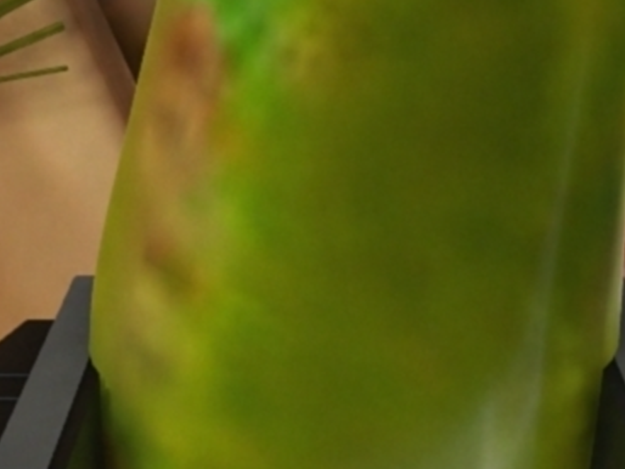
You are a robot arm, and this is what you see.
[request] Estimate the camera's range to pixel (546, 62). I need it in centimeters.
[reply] 9.0 centimeters.
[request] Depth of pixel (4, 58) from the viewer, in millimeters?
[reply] 222 millimeters.
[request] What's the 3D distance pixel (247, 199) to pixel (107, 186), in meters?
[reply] 0.146 meters.
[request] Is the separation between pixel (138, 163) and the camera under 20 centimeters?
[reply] Yes.
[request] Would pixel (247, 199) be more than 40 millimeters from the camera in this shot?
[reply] Yes.
